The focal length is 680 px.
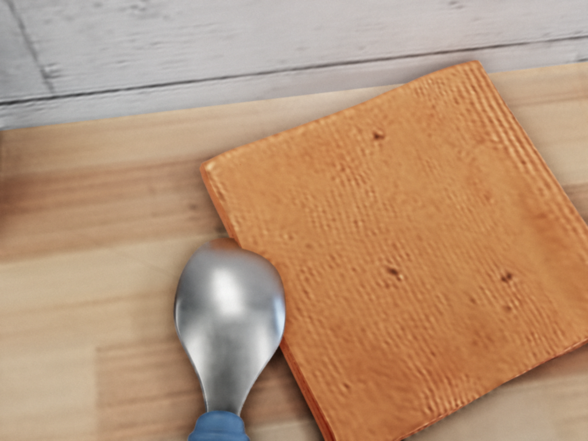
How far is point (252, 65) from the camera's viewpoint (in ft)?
0.713

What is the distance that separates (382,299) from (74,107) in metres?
0.117

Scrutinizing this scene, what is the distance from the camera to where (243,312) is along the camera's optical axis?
181 millimetres

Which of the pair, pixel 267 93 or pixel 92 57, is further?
pixel 267 93

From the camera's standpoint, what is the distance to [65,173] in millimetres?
220

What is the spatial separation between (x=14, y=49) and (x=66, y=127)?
38mm

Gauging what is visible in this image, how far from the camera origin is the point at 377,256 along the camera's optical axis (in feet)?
0.648

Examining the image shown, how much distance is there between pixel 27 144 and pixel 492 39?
158 millimetres

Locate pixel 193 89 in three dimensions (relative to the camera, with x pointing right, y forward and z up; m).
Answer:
(-0.033, 0.223, 0.043)

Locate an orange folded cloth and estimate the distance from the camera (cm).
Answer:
(383, 282), 19.4 cm

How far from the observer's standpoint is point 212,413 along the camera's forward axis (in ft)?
0.572

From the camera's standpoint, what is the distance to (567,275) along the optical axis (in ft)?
0.644

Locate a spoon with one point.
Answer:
(212, 294)

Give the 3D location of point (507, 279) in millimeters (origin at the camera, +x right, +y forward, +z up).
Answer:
(62, 196, -17)

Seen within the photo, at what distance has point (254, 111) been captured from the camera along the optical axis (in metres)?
0.232

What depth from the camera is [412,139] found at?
0.214 metres

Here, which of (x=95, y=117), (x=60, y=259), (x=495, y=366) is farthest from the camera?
(x=95, y=117)

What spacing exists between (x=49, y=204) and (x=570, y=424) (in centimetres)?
16.8

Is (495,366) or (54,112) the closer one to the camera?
(495,366)
